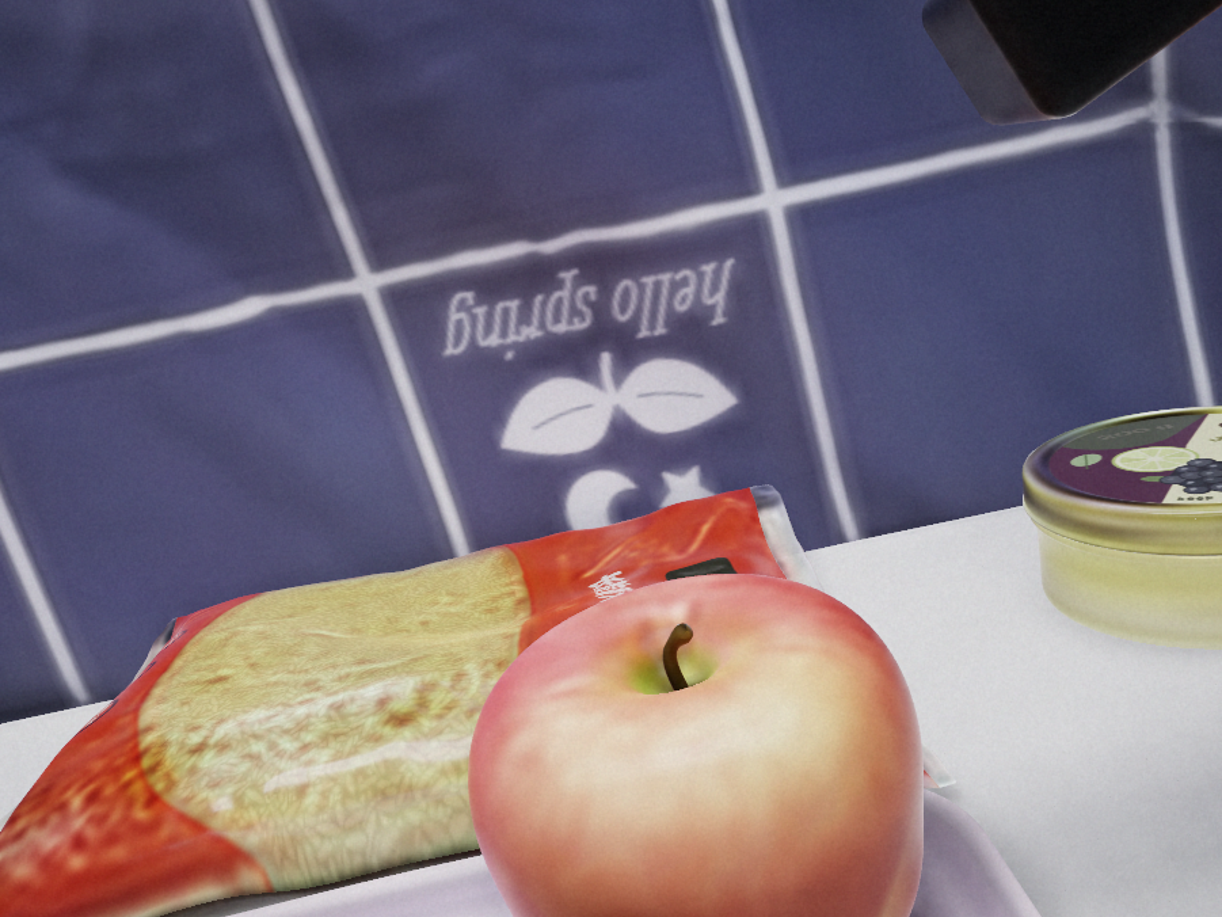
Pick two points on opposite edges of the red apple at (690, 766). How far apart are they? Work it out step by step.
True size ~ 7.7 cm
Endpoints: (495, 683), (922, 866)
Size in the image = sqrt((922 - 495)**2 + (866 - 683)**2) = 465 px
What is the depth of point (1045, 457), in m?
0.327
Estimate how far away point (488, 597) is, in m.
0.339
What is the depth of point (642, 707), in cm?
16.1
